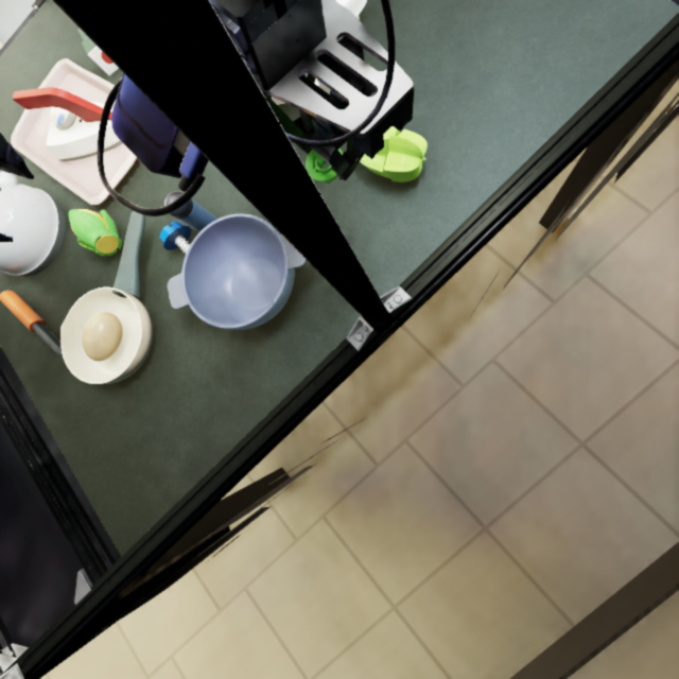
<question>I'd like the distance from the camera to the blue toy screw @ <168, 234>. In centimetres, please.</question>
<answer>about 42.7 cm</answer>
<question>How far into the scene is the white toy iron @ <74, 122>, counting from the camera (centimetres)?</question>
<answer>about 49.2 cm</answer>
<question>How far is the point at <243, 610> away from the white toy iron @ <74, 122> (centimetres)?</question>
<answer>about 131.6 cm</answer>
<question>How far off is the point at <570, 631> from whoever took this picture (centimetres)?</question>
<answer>about 94.2 cm</answer>
